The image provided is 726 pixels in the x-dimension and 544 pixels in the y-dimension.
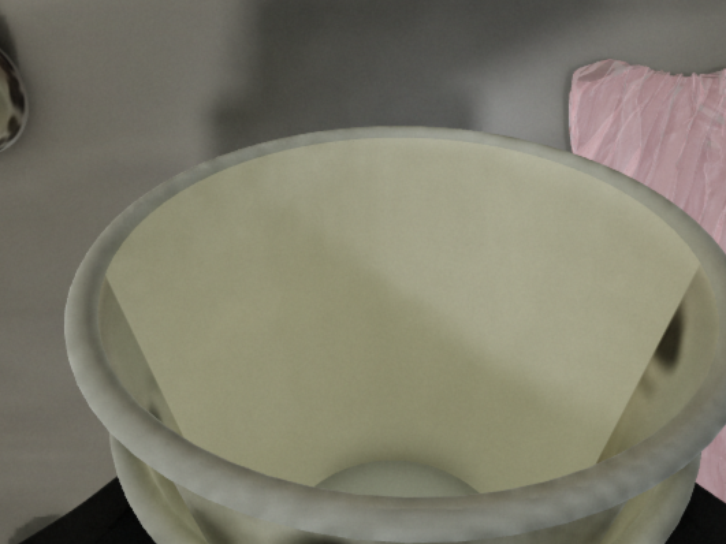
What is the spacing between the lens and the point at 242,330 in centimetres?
10.3

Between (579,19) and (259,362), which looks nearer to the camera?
(259,362)

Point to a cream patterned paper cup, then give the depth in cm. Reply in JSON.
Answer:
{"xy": [334, 260], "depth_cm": 11.1}

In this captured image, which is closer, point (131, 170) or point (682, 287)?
point (682, 287)

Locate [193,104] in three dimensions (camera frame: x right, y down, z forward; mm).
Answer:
(-82, -81, 267)

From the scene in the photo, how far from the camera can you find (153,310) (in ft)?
0.260

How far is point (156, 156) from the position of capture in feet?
0.899

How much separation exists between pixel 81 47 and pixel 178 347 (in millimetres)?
235

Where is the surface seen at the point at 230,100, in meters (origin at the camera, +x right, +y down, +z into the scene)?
(-0.064, -0.083, 0.266)

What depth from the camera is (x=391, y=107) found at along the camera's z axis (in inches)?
10.42

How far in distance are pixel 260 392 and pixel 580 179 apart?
0.072 metres

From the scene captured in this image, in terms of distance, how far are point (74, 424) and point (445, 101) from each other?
27.0 cm

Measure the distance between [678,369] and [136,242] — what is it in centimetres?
7.1

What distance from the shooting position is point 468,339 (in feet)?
0.384

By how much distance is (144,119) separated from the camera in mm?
269

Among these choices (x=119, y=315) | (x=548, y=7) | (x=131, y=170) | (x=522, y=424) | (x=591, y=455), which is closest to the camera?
(x=119, y=315)

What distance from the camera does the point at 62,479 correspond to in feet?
1.072

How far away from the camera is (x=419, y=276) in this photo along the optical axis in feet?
0.374
